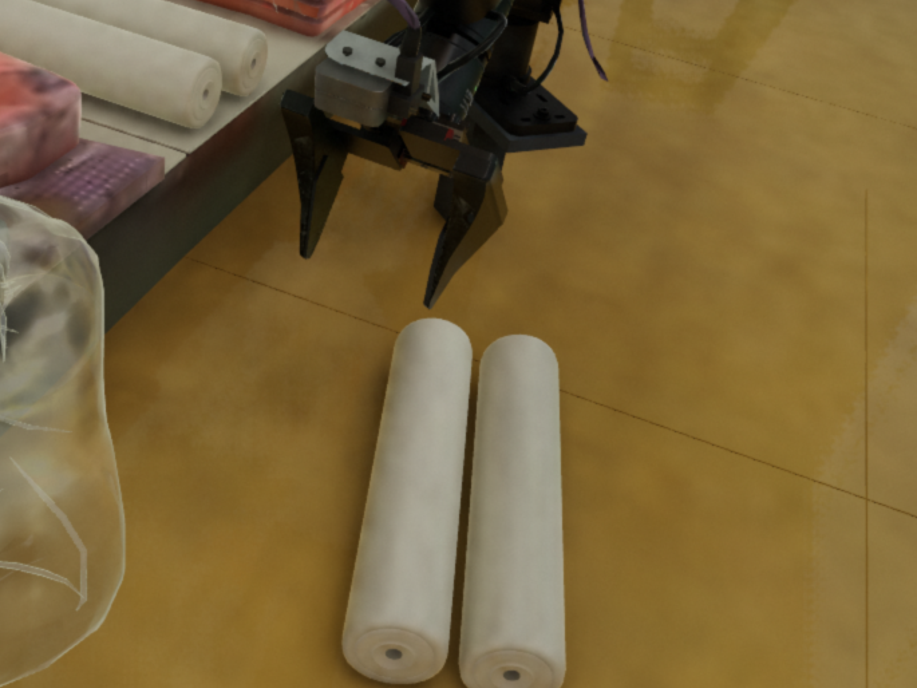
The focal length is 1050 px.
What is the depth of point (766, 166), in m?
1.269
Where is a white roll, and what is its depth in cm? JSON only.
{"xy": [382, 600], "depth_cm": 60.0}
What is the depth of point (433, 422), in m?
0.722
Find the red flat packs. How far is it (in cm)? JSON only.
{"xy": [283, 18], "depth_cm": 109.9}
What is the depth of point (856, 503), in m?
0.817
